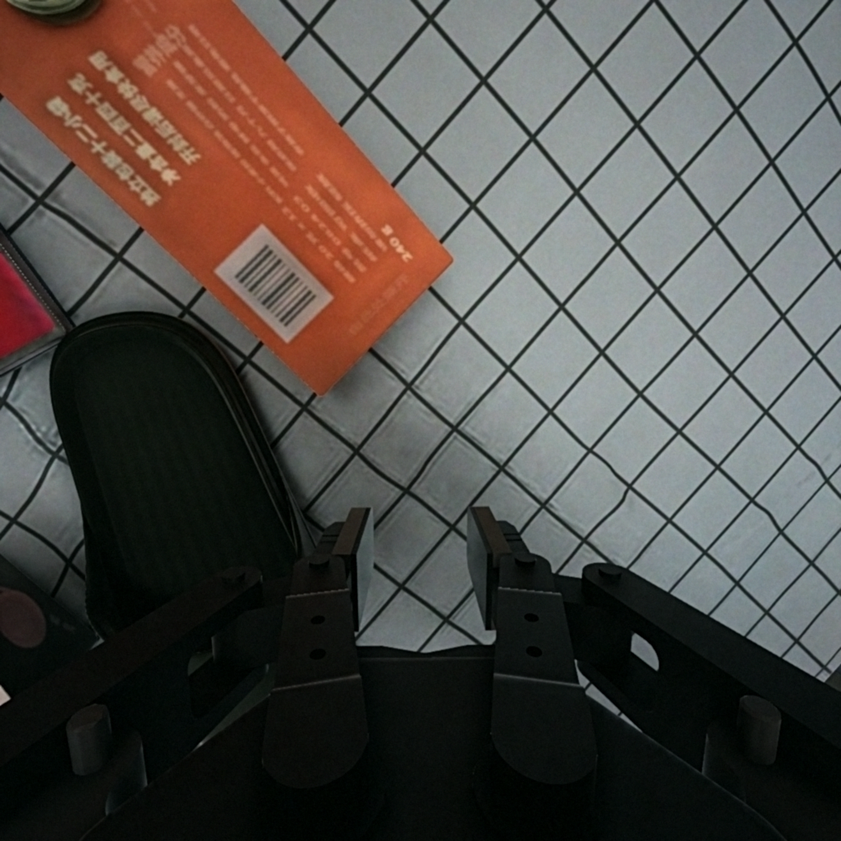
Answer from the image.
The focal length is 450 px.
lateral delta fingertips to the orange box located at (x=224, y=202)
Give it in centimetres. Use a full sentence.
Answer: The left-right offset of the orange box located at (x=224, y=202) with respect to the end effector is 7.6 centimetres to the left.
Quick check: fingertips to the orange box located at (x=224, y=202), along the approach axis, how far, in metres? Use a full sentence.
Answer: Only counting the approach direction, the orange box located at (x=224, y=202) is forward of the fingertip plane by 0.051 metres.
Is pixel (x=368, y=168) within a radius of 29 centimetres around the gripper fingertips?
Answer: yes
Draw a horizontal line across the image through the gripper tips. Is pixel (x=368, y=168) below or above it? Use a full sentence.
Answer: In the image, pixel (x=368, y=168) is above the gripper tips.
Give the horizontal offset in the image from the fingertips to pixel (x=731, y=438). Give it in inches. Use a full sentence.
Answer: The side offset from the fingertips to pixel (x=731, y=438) works out to 8.0 inches to the right.
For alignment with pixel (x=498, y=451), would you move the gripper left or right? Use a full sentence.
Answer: To bring the tool in line with pixel (x=498, y=451), nudge it right.
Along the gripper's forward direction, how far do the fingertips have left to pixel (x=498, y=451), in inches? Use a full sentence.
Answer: The forward distance from the fingertips along the tool axis to pixel (x=498, y=451) is 4.9 inches.
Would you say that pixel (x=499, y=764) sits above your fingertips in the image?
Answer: No.
